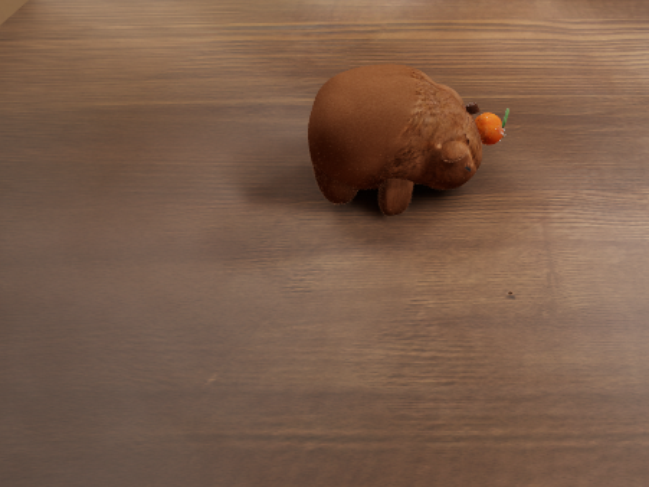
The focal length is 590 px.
Of the brown animal toy located at 389,104 and the spot at 235,120, which lies nearer to the camera? -> The brown animal toy located at 389,104
So how far away from us is the spot at 632,15 in this picture? I need it in cm. Round it. -> 55 cm
How far from the spot at 222,414 is the brown animal toy located at 389,104? I need it in cm. Round it. -> 18 cm
Is the spot at 479,133 or the spot at 78,450 the nearer one? -> The spot at 78,450
How far from the camera would you say the spot at 497,349 is? I need it in cm. Round it. -> 32 cm
If I'm looking through this camera, how far away is the spot at 222,414? I need it in cm. Round it. -> 32 cm
